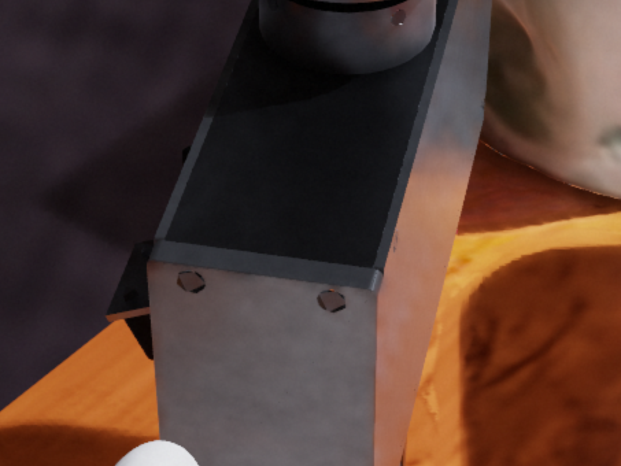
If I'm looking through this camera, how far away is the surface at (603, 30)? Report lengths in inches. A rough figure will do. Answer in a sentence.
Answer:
The z-distance from the camera to the surface at (603, 30) is 25 in.
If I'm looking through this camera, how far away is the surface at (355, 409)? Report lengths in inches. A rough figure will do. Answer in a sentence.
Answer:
The z-distance from the camera to the surface at (355, 409) is 16 in.
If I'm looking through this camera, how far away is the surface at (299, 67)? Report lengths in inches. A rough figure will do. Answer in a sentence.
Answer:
The z-distance from the camera to the surface at (299, 67) is 17 in.
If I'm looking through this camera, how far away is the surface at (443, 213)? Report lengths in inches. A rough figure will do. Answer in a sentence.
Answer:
The z-distance from the camera to the surface at (443, 213) is 19 in.
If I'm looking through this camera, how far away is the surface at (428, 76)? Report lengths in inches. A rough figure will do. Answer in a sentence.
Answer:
The z-distance from the camera to the surface at (428, 76) is 17 in.
